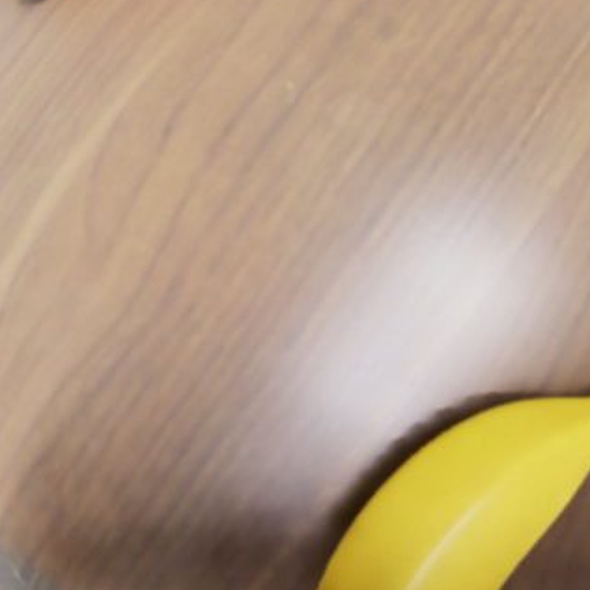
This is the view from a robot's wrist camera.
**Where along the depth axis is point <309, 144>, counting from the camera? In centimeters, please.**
12.2 cm from the camera.

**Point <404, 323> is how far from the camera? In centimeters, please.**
About 11.7 cm from the camera.

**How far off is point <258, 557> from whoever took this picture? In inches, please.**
It's 4.7 in away.

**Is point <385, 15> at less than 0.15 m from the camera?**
Yes.

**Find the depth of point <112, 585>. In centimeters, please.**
Close to 12.5 cm.

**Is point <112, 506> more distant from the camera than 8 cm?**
Yes.

